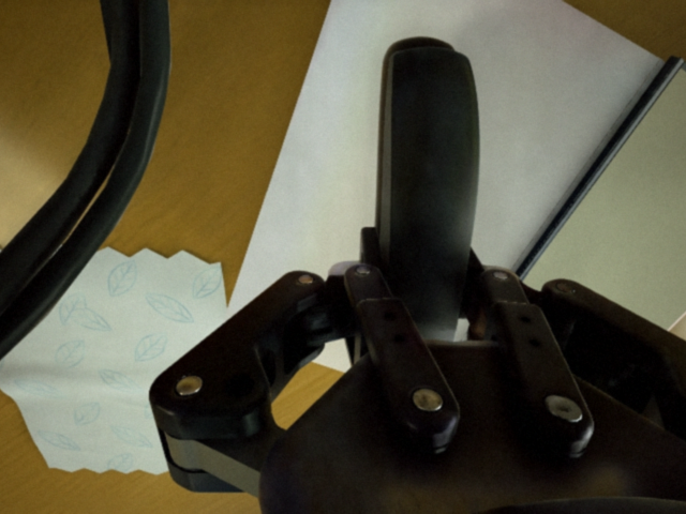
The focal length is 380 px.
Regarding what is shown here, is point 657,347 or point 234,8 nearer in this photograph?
point 657,347

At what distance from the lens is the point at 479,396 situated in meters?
0.078

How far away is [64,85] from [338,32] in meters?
0.165

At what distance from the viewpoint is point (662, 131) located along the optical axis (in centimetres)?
17.9

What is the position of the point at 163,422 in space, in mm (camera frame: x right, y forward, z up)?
(-35, 75, -32)

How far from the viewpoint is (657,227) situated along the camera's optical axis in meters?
0.212

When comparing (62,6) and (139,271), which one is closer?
(62,6)

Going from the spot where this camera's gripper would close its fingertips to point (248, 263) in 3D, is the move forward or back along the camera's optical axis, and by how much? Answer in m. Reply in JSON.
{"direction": "forward", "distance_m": 0.050}

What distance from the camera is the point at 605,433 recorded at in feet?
0.232

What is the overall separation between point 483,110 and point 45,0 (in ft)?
0.761

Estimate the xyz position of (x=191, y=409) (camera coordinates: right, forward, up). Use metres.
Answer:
(-0.029, 0.072, -0.029)

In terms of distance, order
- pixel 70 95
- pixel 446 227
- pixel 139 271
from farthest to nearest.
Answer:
pixel 139 271, pixel 70 95, pixel 446 227

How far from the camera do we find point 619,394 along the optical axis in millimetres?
102

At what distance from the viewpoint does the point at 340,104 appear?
17.7 cm

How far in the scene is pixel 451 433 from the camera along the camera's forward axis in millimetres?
66

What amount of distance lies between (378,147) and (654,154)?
5.80 inches

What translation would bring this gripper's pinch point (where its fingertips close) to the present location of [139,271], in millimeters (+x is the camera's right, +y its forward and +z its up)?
(-173, 106, -14)

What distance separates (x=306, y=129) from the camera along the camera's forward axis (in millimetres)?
183

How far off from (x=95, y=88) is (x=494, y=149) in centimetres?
22.3

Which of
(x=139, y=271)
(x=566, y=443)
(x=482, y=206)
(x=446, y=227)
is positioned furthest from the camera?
(x=139, y=271)

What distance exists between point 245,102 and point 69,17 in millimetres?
97

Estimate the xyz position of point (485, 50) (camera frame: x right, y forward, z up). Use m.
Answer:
(0.064, 0.166, 0.092)

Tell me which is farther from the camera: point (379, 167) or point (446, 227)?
point (379, 167)

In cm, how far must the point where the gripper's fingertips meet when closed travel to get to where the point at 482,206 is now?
6.0

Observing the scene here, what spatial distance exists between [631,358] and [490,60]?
136 millimetres

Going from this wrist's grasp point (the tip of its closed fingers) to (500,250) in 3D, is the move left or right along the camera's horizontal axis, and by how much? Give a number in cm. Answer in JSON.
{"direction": "right", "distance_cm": 5.9}

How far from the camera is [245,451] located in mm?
74
